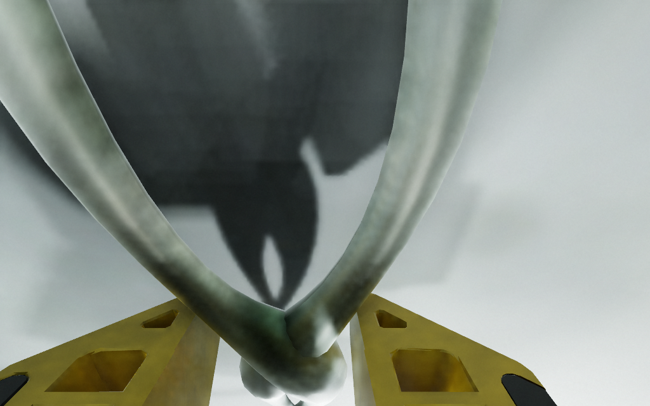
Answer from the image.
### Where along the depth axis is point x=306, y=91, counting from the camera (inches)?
Roughly 3.3 inches.

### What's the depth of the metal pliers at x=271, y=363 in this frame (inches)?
Roughly 3.5 inches.

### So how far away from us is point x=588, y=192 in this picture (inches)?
Roughly 4.1 inches.

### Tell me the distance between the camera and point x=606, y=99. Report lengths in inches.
Roughly 3.4 inches.

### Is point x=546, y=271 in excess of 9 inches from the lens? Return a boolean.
False

